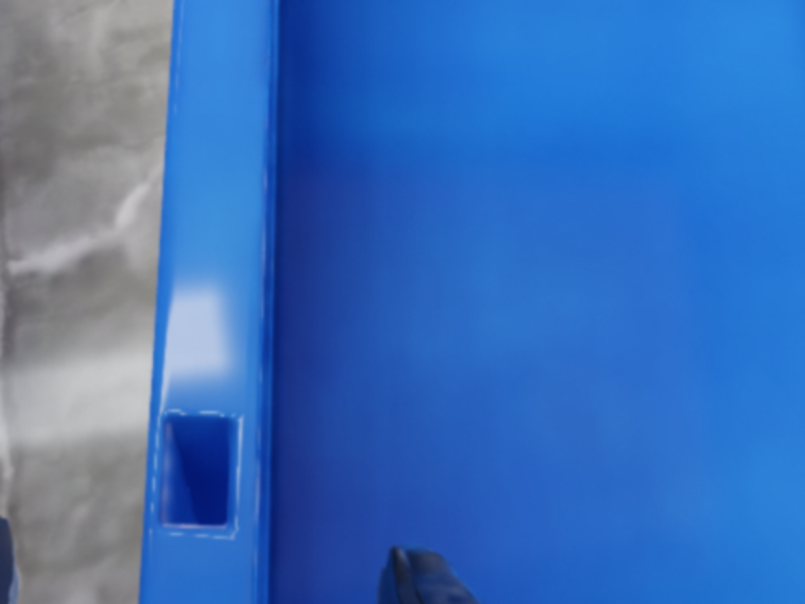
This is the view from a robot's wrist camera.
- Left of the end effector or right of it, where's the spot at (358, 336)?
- Right.
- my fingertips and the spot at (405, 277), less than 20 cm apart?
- Yes.
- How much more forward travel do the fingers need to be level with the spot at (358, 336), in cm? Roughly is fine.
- 10 cm.
